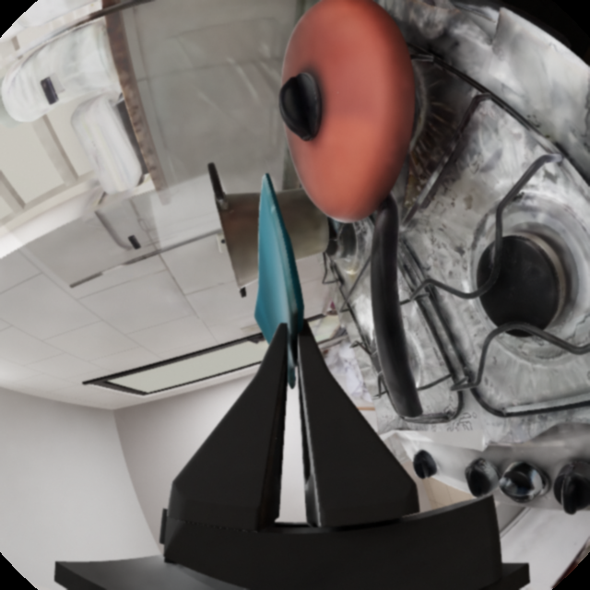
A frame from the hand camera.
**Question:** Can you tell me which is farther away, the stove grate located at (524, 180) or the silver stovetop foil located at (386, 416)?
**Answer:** The silver stovetop foil

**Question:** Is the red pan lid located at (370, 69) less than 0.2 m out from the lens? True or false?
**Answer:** True

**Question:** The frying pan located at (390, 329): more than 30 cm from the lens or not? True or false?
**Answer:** False

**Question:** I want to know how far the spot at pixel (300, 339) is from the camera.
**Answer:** 8.9 cm

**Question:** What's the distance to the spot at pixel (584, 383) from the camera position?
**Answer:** 10.0 cm

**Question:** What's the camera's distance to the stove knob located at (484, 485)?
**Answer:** 20.1 cm

